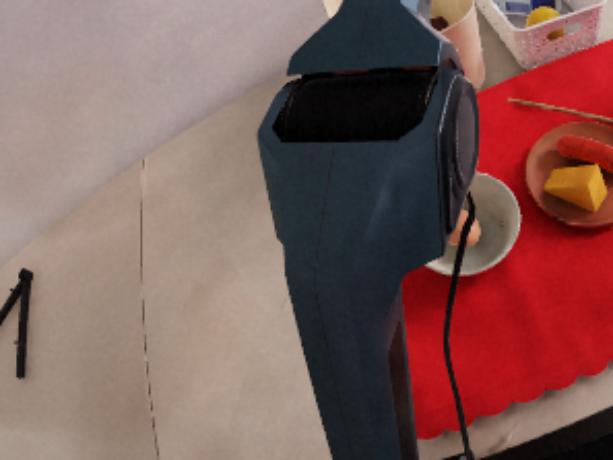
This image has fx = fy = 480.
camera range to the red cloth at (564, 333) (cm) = 44.2
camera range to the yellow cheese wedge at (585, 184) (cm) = 45.4
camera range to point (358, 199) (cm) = 19.5
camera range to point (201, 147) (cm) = 87.2
